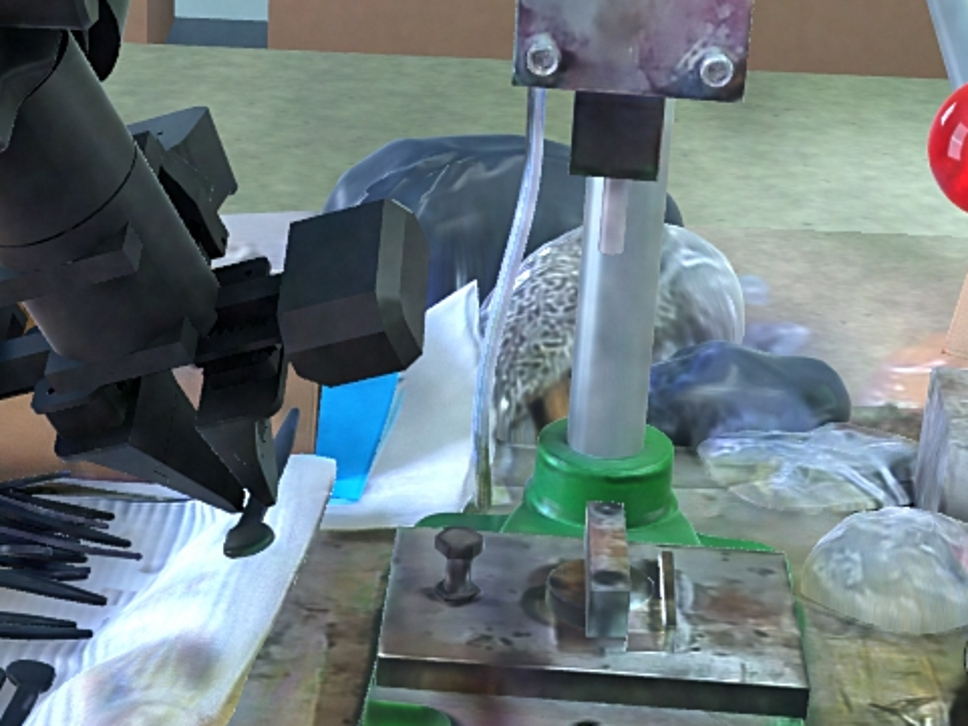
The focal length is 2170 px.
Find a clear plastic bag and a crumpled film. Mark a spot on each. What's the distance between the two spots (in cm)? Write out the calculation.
Clear plastic bag: pixel (900, 560), depth ≈ 87.9 cm
Crumpled film: pixel (812, 463), depth ≈ 100.0 cm
Offset across the image ≈ 3.1 cm
Depth offset = 100.0 - 87.9 = 12.1 cm
Straight-line distance = √(offset across the image² + depth offset²) = √(3.1² + 12.1²) = 12.5 cm
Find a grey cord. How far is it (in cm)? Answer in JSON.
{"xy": [536, 145], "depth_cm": 81.9}
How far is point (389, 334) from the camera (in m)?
0.67
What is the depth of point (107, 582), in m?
0.89
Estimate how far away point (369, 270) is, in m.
0.68
